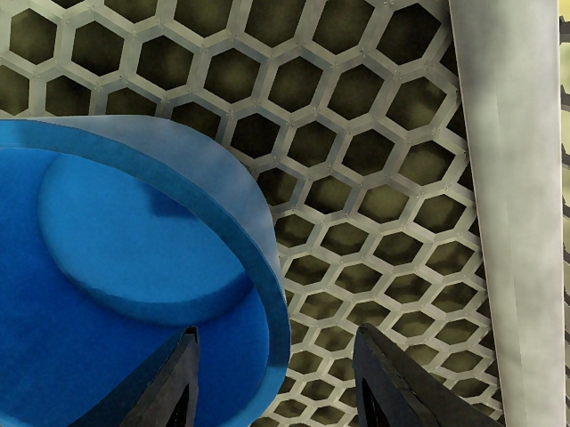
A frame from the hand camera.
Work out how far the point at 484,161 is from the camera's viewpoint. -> Approx. 108 millimetres
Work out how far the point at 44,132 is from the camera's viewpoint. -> Approx. 67 millimetres
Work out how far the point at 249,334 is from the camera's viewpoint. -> Approx. 124 millimetres
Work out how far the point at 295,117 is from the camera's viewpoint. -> Approx. 119 millimetres
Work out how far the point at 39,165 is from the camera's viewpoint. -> Approx. 118 millimetres
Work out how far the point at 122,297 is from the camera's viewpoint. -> Approx. 152 millimetres
